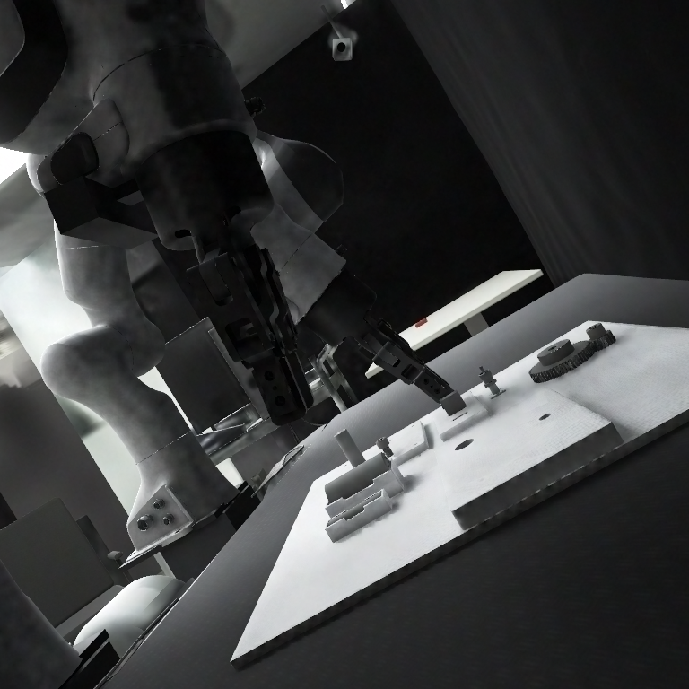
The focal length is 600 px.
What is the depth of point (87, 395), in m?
0.98
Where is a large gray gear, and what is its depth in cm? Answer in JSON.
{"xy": [567, 354], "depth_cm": 55.4}
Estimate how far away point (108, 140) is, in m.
0.34
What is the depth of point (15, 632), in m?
0.56
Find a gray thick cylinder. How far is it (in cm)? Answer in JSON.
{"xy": [354, 480], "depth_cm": 50.5}
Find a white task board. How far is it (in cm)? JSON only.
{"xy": [649, 366], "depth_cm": 43.0}
